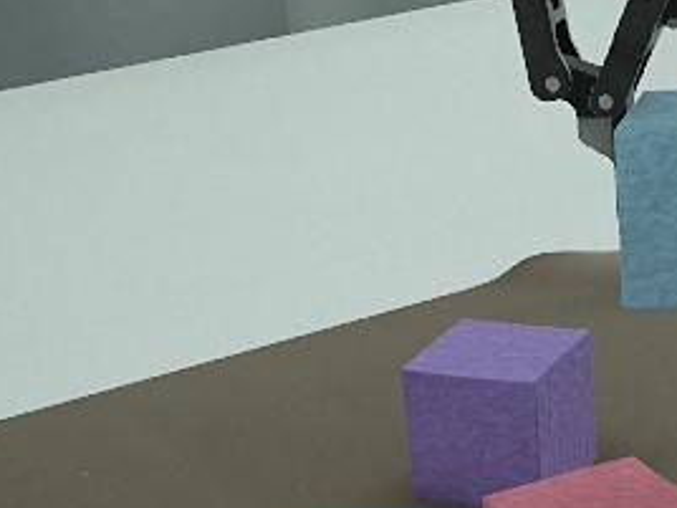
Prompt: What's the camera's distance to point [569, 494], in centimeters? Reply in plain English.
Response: About 67.1 centimetres.

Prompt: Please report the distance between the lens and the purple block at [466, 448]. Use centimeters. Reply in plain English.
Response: The camera is 80.0 centimetres from the purple block at [466, 448].

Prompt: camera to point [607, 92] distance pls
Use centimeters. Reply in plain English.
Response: It's about 64.3 centimetres away.

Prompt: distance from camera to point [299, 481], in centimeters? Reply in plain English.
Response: Depth: 85.5 centimetres.

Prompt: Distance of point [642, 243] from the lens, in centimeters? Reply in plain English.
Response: About 63.2 centimetres.

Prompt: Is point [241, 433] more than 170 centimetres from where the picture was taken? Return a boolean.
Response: false

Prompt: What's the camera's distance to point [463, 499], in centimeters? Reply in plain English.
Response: Depth: 80.9 centimetres.

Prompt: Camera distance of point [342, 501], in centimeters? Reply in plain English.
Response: 83.0 centimetres from the camera.

